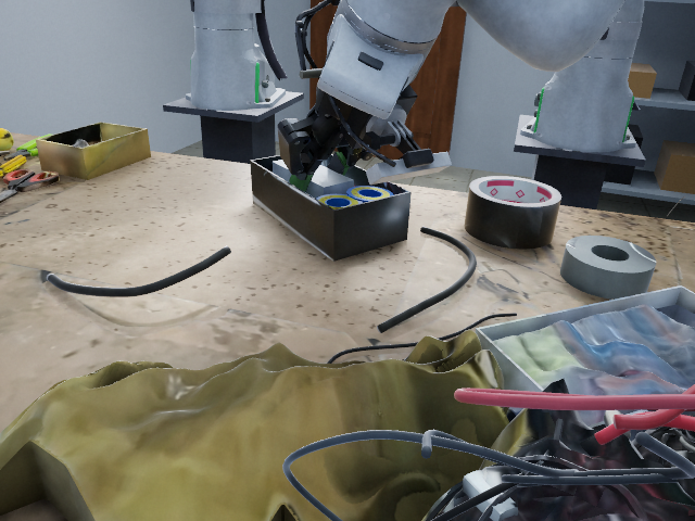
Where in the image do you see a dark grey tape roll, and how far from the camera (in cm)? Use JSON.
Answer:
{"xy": [602, 254], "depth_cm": 56.4}

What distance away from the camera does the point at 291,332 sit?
457 millimetres

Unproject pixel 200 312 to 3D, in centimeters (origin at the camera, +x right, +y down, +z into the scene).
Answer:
(-12.3, 4.3, 47.8)

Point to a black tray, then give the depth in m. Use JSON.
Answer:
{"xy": [374, 233], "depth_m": 0.587}

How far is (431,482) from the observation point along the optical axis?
28.4 cm

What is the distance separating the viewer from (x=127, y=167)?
80.1 cm

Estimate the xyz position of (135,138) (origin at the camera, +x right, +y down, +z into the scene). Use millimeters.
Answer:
(-299, -172, 808)

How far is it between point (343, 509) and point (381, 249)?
0.356 m

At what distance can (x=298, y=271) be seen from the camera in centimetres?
54.8

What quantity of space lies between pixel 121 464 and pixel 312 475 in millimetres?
89

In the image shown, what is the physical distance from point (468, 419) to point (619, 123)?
792 mm

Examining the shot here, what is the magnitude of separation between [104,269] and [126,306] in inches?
2.98

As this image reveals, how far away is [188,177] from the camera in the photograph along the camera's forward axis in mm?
774

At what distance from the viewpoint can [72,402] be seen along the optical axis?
0.304 metres

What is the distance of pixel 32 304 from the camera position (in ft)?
1.572

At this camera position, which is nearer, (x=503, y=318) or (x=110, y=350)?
(x=110, y=350)

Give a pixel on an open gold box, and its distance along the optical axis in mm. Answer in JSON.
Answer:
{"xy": [87, 161], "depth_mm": 740}

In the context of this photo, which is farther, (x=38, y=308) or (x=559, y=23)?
(x=38, y=308)

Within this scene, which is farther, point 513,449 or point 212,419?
point 212,419

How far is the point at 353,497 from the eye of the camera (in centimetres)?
28.3
